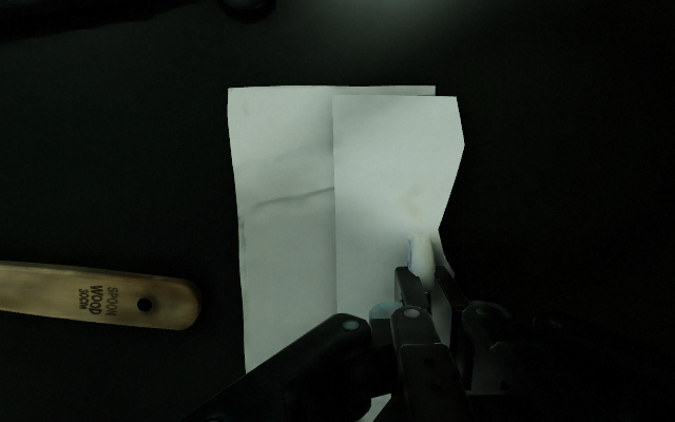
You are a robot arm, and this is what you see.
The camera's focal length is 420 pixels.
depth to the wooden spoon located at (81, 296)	17.3 cm
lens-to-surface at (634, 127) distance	16.6 cm
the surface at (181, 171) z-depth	17.0 cm
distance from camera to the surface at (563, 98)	16.3 cm
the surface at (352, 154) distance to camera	16.2 cm
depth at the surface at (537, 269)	18.1 cm
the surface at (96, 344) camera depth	18.9 cm
